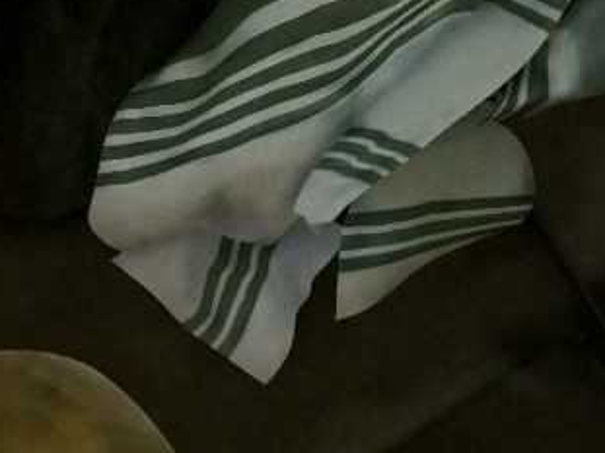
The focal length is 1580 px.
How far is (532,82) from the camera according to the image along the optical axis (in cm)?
76.6

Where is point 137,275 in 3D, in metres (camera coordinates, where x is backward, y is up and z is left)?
(-0.797, -0.024, 0.083)

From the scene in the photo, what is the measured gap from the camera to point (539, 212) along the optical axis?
0.949 m

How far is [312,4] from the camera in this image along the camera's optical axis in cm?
74.6

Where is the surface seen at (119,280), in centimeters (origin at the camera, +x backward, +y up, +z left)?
(-86.8, -3.0, 10.0)

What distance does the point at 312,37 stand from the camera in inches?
29.43

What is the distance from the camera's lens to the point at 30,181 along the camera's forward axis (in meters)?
0.833

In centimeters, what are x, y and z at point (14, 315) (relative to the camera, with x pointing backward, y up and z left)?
(-84.5, -4.8, 15.4)

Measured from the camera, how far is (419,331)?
911mm

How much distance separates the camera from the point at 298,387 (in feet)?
2.887

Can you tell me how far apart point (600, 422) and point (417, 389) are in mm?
106

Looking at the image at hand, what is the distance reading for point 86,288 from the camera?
2.826 ft

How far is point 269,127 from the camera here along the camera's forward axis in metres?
0.754
